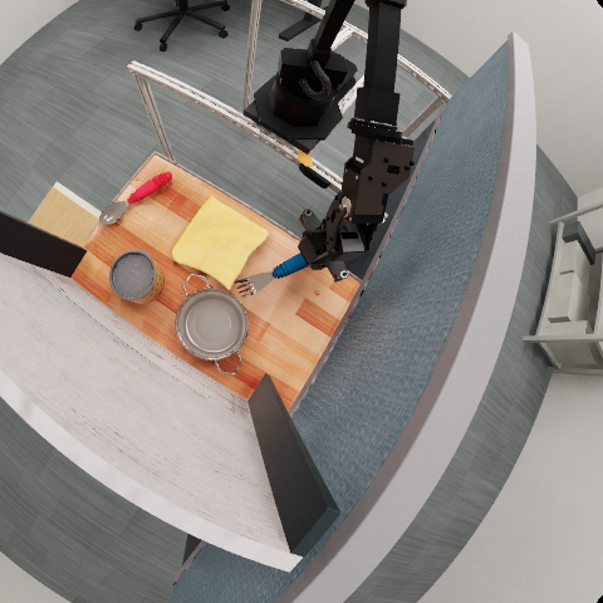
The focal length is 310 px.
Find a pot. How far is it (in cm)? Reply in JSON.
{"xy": [215, 310], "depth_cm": 44.9}
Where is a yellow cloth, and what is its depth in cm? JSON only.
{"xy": [212, 251], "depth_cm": 44.6}
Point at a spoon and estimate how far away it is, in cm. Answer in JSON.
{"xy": [107, 216], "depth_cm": 43.8}
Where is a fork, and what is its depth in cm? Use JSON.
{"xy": [258, 279], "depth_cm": 42.4}
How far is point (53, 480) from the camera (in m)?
1.003
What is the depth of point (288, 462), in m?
0.181
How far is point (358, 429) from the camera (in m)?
0.249
